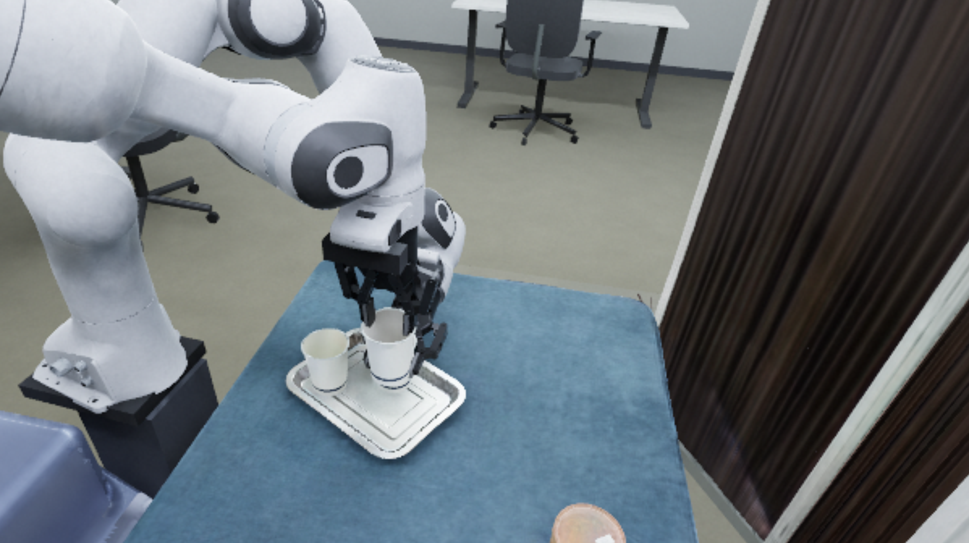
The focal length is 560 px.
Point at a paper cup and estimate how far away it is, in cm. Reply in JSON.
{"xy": [395, 359], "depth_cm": 75.6}
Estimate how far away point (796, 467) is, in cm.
117.5
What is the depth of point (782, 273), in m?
1.138
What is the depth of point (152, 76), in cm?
47.2
